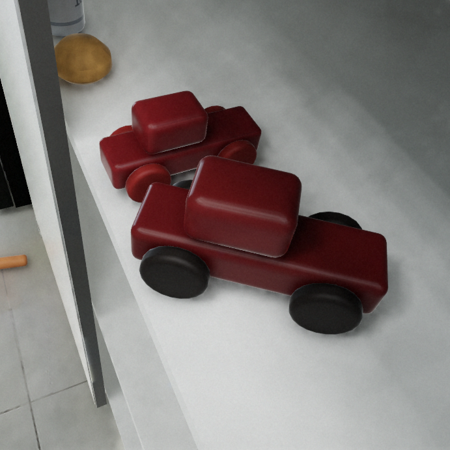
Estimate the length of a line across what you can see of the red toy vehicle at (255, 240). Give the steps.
Real span ≈ 16.2 cm
Edges: (137, 212), (387, 273)
Span in the image = √((387 − 137)² + (273 − 212)²) = 257 px
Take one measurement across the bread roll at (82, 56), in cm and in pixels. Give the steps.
Real span ≈ 5.1 cm
Edges: (79, 33), (87, 84)
Span in the image = √((87 − 79)² + (84 − 33)²) = 52 px
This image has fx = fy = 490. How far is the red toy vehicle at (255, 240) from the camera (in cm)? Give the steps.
Depth = focal length × real span / span in the image = 490 × 16.2 / 257 = 30.9 cm
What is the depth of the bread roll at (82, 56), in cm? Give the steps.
Depth = focal length × real span / span in the image = 490 × 5.1 / 52 = 48.1 cm
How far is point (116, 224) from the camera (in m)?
0.369
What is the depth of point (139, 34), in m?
0.541
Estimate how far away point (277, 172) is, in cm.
29.8
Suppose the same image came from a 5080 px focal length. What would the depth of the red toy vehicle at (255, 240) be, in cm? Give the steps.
Depth = focal length × real span / span in the image = 5080 × 16.2 / 257 = 320.2 cm
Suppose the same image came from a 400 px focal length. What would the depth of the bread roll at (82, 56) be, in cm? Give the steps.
Depth = focal length × real span / span in the image = 400 × 5.1 / 52 = 39.2 cm
